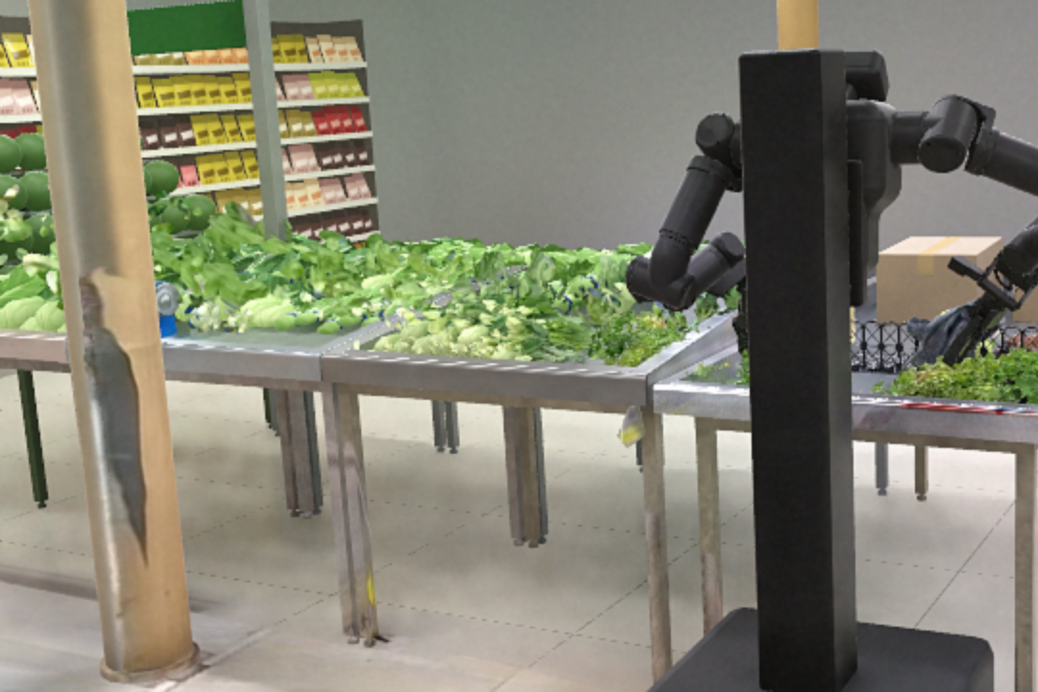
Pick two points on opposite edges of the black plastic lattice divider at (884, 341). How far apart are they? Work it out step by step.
True size ≈ 11.4 cm
Endpoints: (883, 372), (885, 325)
Size in the image = √((885 − 883)² + (372 − 325)²) = 47 px
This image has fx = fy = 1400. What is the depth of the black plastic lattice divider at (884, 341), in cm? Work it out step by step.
Depth = focal length × true size ÷ size in the image = 1400 × 11.4 ÷ 47 = 339.6 cm
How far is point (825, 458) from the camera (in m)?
2.492
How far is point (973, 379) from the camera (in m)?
2.981
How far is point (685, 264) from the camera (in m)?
2.715
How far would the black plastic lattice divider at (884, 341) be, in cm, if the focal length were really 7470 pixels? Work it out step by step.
Depth = focal length × true size ÷ size in the image = 7470 × 11.4 ÷ 47 = 1811.9 cm
